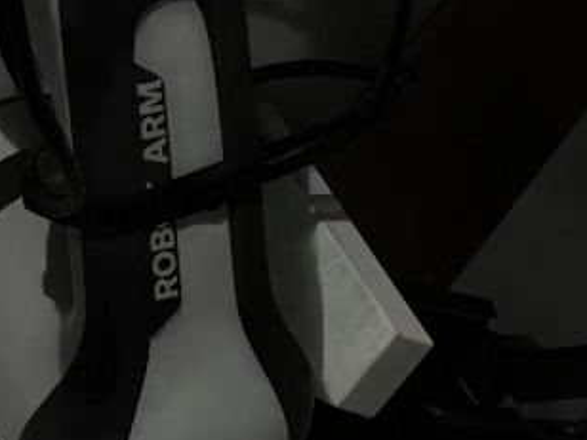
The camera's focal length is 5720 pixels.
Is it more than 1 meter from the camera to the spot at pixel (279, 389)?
Yes

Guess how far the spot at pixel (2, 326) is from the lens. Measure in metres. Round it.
That's 1.9 meters.

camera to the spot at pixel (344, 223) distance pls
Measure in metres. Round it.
Roughly 2.0 meters from the viewpoint.

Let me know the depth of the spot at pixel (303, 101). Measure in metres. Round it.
It's roughly 2.4 meters from the lens.

